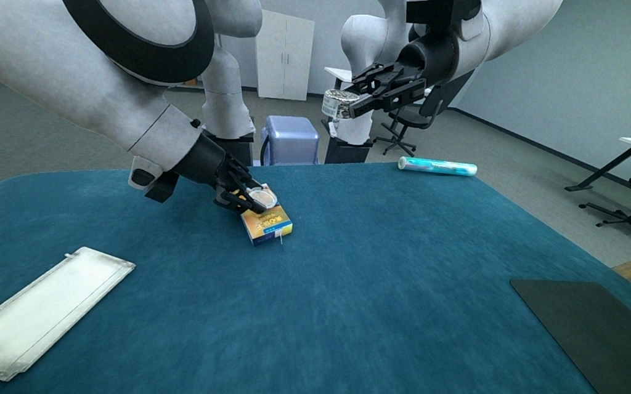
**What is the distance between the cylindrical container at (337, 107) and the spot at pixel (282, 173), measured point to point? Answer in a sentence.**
Between the cylindrical container at (337, 107) and the spot at pixel (282, 173), the distance is 32.1 cm.

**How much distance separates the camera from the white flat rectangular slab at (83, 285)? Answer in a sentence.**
The white flat rectangular slab at (83, 285) sits 27.4 cm from the camera.

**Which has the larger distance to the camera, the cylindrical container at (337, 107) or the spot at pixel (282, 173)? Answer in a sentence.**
Comparing how far the cylindrical container at (337, 107) and the spot at pixel (282, 173) are from the camera, the farther is the spot at pixel (282, 173).

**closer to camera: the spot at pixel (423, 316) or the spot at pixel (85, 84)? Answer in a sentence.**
Weighing the spot at pixel (423, 316) against the spot at pixel (85, 84) for camera distance, the nearer is the spot at pixel (85, 84).

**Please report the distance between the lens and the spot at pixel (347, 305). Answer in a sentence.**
In this image, the depth of the spot at pixel (347, 305) is roughly 31.8 cm.

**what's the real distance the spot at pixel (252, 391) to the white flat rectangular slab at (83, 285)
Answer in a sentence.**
Going straight from the spot at pixel (252, 391) to the white flat rectangular slab at (83, 285) covers 29.3 cm.

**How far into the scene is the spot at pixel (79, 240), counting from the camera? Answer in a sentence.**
The estimated depth of the spot at pixel (79, 240) from the camera is 32.6 cm.

